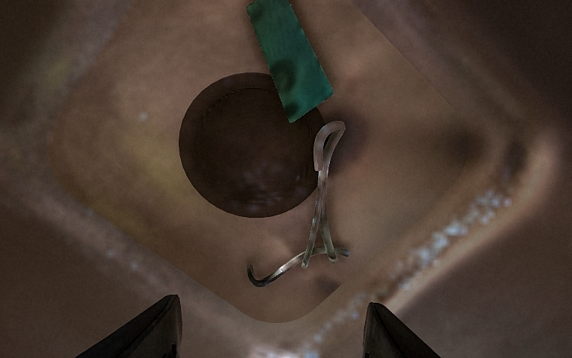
Estimate depth: the looped wire utensil at pixel 325,155. Measure in centimeters. Use a full sentence.
Answer: The looped wire utensil at pixel 325,155 has a depth from the camera of 22.7cm.
Order pixel 261,159 and the green rectangular block at pixel 299,98 by distance to the camera: which is closest? Use a full sentence.
Answer: Between pixel 261,159 and the green rectangular block at pixel 299,98, the one closer to the camera is the green rectangular block at pixel 299,98.
closer to camera: pixel 527,307 or pixel 329,170? Use a full sentence.
Answer: Between pixel 329,170 and pixel 527,307, the nearer to the camera turns out to be pixel 527,307.
From the camera, how far is pixel 190,252 in centimeters? Use a full sentence.
Answer: The image puts pixel 190,252 at a depth of 26.1cm.
In this photo, does pixel 529,66 lie less than 8cm from the point the shot was taken from?
Answer: No.
Depth of pixel 126,66 from the viewer in centimeters? Use a full sentence.
Answer: The distance from the camera to pixel 126,66 comes out to 21.4cm.
